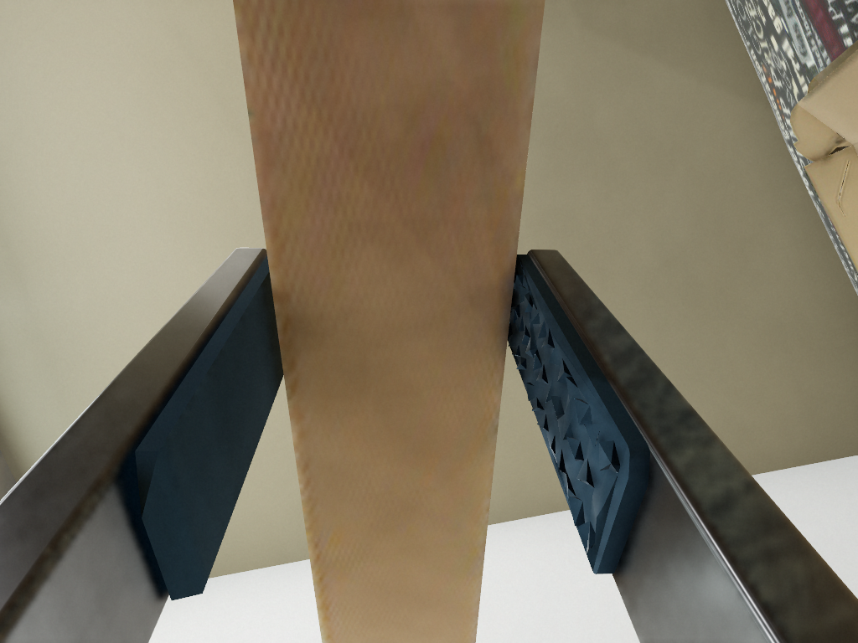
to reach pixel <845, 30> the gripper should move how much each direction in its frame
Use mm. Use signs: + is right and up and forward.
+310, +56, +299

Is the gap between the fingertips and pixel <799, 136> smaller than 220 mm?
nope

